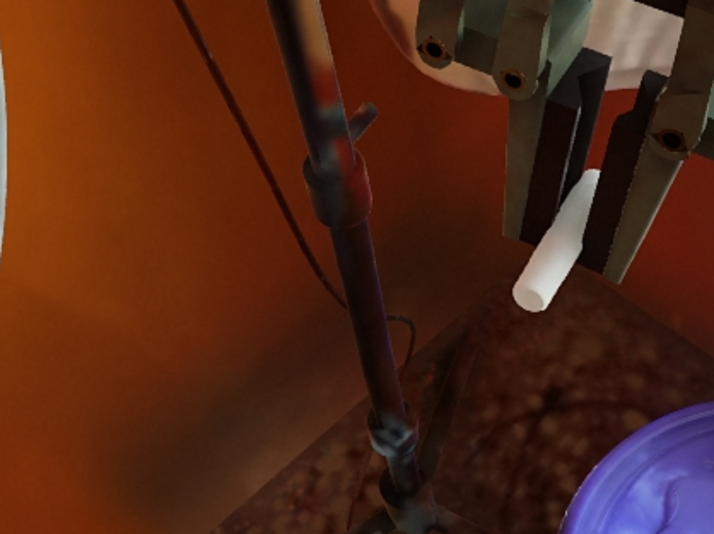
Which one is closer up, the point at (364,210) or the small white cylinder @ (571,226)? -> small white cylinder @ (571,226)
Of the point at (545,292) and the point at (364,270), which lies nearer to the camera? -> point at (545,292)
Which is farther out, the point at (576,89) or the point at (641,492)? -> point at (641,492)
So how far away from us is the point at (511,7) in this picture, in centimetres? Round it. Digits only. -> 21
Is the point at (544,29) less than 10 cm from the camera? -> no
